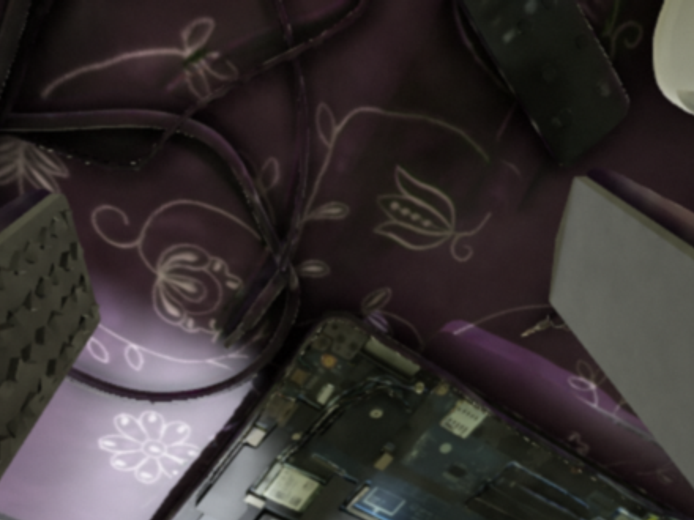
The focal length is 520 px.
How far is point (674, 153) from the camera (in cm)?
22.7
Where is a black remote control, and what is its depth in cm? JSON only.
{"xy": [571, 76], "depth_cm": 20.0}
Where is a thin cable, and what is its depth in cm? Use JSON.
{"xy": [246, 325], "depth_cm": 23.2}
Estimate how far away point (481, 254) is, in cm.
23.8
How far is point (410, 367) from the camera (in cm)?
24.2
